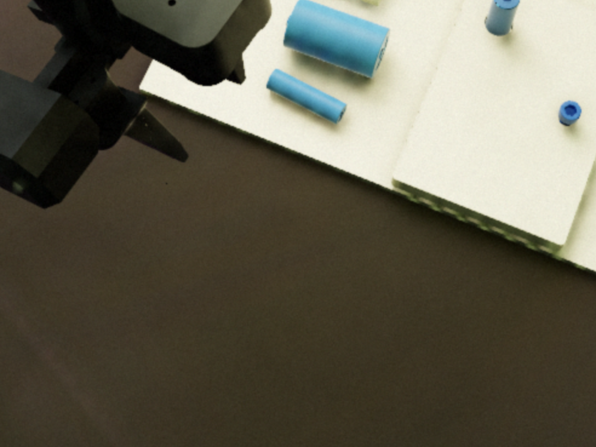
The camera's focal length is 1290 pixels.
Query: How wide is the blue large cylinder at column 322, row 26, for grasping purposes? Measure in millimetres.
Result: 32 mm
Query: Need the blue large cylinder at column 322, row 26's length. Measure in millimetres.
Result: 63 mm
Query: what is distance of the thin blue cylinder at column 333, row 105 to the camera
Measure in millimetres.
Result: 782 mm
